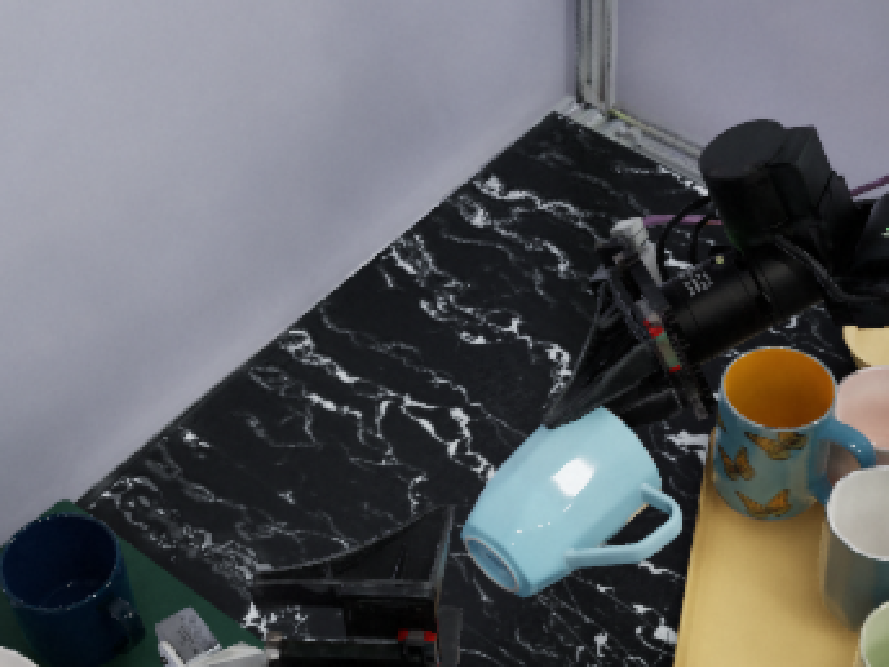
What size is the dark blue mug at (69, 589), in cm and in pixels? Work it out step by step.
True size ≈ 11.9 cm
Edges: (41, 517), (100, 666)
Size in the image = √((100 - 41)² + (666 - 517)²) = 160 px
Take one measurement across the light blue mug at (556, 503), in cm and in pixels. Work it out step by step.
True size ≈ 12.9 cm
Edges: (460, 533), (658, 472)
Size in the image = √((658 - 460)² + (533 - 472)²) = 207 px
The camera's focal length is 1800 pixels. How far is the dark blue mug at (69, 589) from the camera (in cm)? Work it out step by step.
Depth = focal length × true size / size in the image = 1800 × 11.9 / 160 = 133.9 cm
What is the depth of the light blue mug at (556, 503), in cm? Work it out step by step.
Depth = focal length × true size / size in the image = 1800 × 12.9 / 207 = 112.2 cm
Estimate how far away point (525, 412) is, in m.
1.50
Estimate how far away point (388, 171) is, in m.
1.65
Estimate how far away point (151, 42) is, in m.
1.32
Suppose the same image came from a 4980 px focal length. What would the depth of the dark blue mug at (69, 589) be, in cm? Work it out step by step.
Depth = focal length × true size / size in the image = 4980 × 11.9 / 160 = 370.4 cm
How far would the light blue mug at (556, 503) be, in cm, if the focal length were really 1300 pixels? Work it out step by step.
Depth = focal length × true size / size in the image = 1300 × 12.9 / 207 = 81.0 cm
